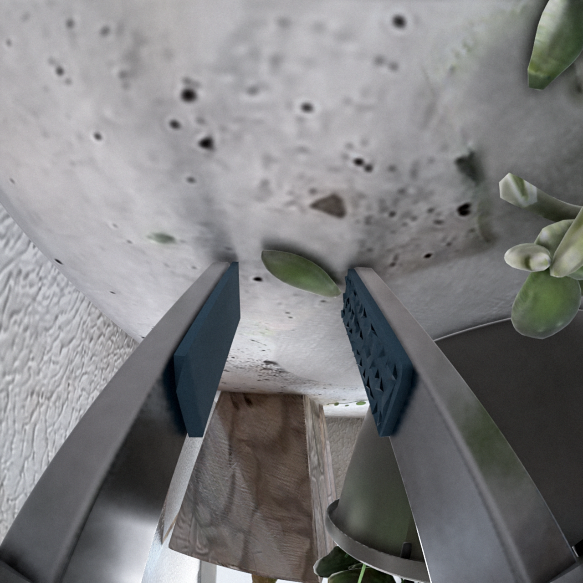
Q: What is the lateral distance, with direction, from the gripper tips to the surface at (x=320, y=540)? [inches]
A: right: 1.3
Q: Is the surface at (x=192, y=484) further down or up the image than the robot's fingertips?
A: Down
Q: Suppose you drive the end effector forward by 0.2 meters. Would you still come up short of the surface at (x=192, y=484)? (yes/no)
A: No
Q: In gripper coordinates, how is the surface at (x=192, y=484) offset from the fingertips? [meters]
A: left: 0.126, then down: 0.306, then forward: 0.098
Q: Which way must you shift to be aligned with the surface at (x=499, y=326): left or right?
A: right
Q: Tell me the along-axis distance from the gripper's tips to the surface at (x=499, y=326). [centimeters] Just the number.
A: 1.4
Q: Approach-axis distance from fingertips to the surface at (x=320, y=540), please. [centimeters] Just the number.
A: 3.4
